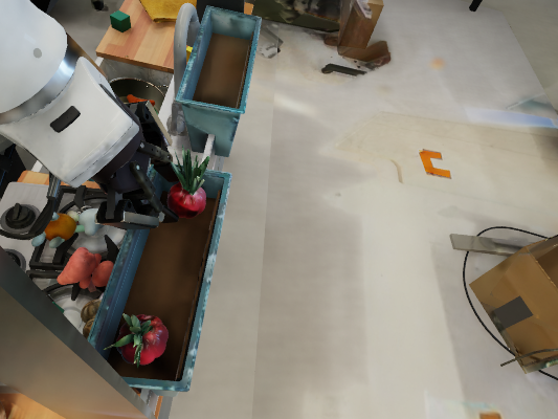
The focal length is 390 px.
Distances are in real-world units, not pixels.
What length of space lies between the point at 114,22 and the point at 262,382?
3.162ft

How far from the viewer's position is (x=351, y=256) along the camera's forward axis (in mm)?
1363

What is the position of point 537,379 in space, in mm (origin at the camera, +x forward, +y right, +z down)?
(1236, 851, 560)

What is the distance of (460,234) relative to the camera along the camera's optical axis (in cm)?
151.9

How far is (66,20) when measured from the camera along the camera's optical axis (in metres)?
1.756

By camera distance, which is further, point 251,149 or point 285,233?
point 251,149

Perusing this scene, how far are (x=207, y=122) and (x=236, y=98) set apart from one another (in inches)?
3.02

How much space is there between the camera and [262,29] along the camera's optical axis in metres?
2.027

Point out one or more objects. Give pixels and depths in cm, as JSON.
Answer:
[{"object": "pinkish-red plush toy", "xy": [77, 272], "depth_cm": 50.5}, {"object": "stove knob", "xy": [17, 221], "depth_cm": 56.9}, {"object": "teal planter", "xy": [219, 66], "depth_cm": 69.2}, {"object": "radish", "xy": [179, 201], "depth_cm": 47.8}]

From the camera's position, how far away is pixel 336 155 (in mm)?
1626

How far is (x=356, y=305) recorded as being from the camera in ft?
4.138

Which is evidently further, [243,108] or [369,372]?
[369,372]

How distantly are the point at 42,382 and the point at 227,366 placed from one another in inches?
34.96

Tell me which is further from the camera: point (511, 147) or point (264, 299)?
point (511, 147)

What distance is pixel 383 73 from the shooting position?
203.4cm

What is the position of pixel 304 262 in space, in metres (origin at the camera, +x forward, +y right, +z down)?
(1.313, 0.086, 0.179)

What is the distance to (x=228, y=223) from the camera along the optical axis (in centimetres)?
134.1

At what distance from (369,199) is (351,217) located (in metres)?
0.128
